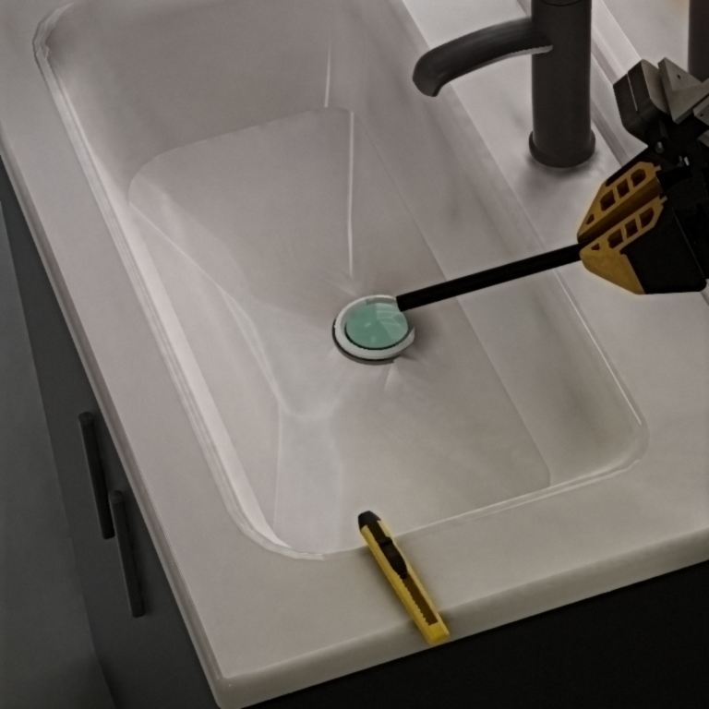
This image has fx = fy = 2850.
The estimated depth of the black pen near x=430, y=291 from the camera is 1.65 meters.
The surface at x=450, y=228 appears at a camera distance of 2.00 meters.
In this image, the depth of the surface at x=337, y=472 is roughly 1.90 meters.
The surface at x=684, y=653 lies at roughly 1.80 meters from the camera.
Comparing how far the surface at x=316, y=578 and the surface at x=438, y=266 are from the camera, the nearer is the surface at x=316, y=578.
The surface at x=449, y=481 appears at a camera distance of 1.88 meters.
In camera coordinates, the surface at x=649, y=642 has a depth of 1.78 meters.
